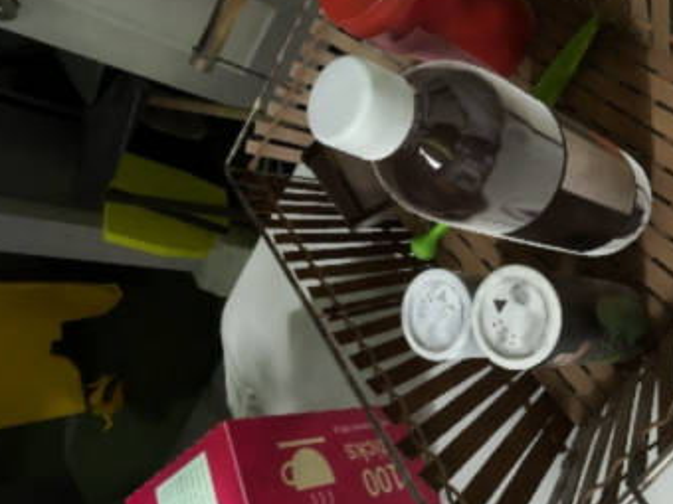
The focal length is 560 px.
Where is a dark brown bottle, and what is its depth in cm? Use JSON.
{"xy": [527, 151], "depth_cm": 19.3}
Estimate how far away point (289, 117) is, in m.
0.413
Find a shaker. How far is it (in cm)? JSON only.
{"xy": [519, 309], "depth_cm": 22.6}
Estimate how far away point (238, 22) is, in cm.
161.3
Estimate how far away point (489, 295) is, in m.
0.239
